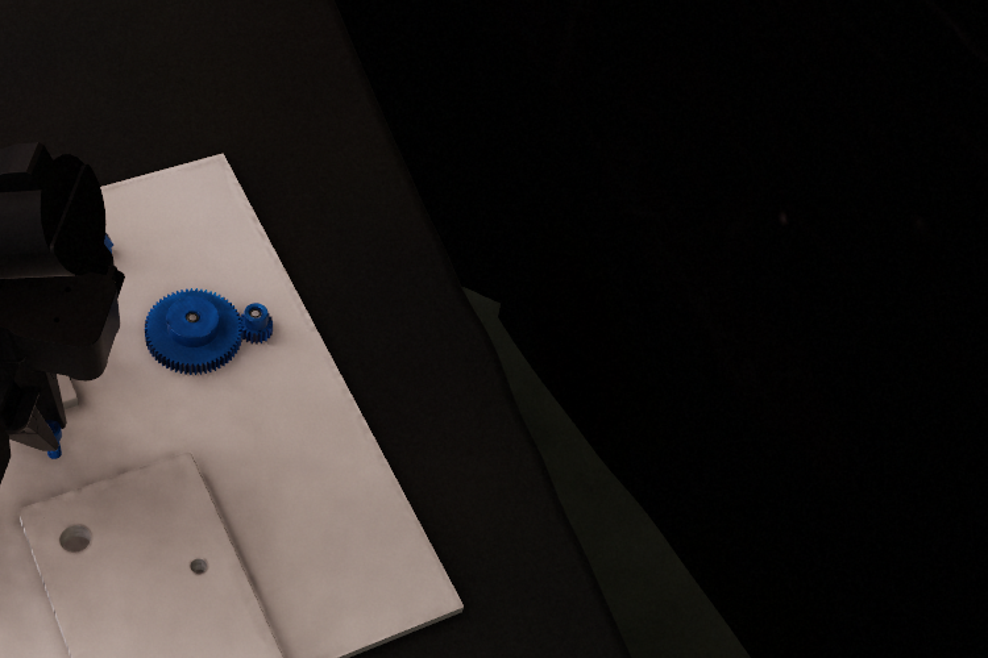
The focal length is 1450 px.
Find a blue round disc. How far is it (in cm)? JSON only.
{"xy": [218, 321], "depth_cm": 92.1}
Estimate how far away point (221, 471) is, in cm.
88.3
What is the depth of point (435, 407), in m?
0.930
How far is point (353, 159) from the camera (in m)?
1.044
